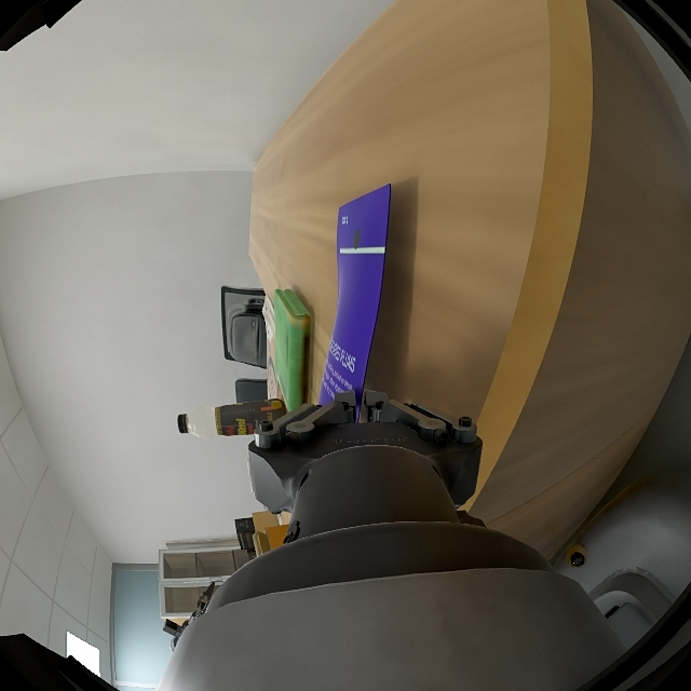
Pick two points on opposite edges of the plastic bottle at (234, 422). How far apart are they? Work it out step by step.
Actual size ≈ 6.5 cm
Edges: (233, 403), (236, 435)
Size in the image = √((236 - 233)² + (435 - 403)²) = 32 px
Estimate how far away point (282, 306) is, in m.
0.47
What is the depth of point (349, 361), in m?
0.23
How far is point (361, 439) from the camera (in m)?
0.12
